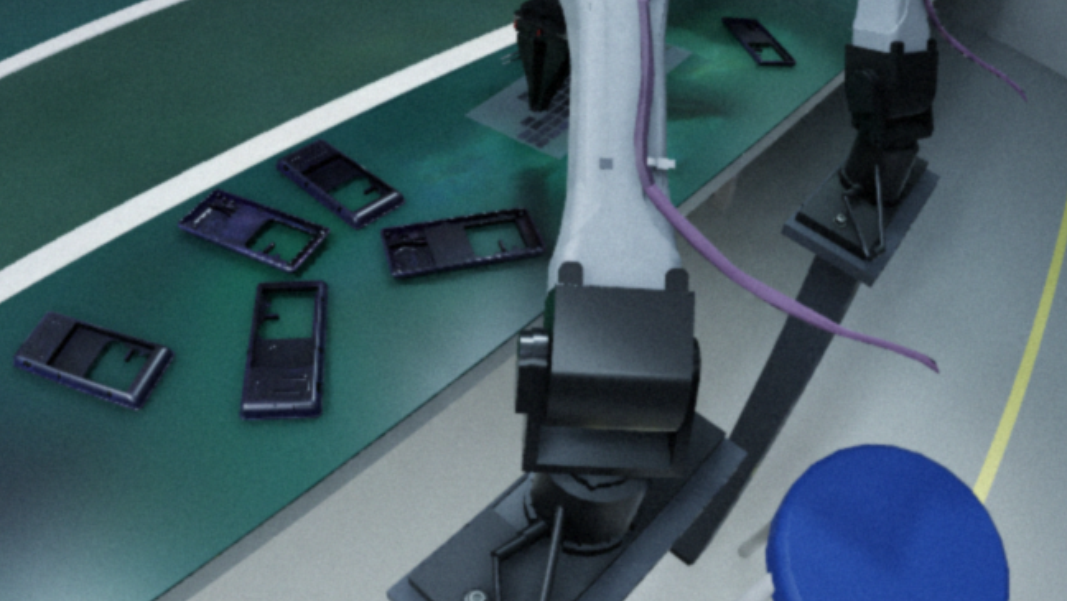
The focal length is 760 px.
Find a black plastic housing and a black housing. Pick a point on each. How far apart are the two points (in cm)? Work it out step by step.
Black plastic housing: at (316, 178), depth ≈ 66.4 cm
Black housing: at (270, 389), depth ≈ 48.7 cm
Gap in the image plane ≈ 16.0 cm
Depth gap = 66.4 - 48.7 = 17.7 cm
Distance = sqrt(gap in the image plane^2 + depth gap^2) = sqrt(16.0^2 + 17.7^2) = 23.9 cm
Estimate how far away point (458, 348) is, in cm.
53.4
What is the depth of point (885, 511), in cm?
74.8
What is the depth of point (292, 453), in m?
0.465
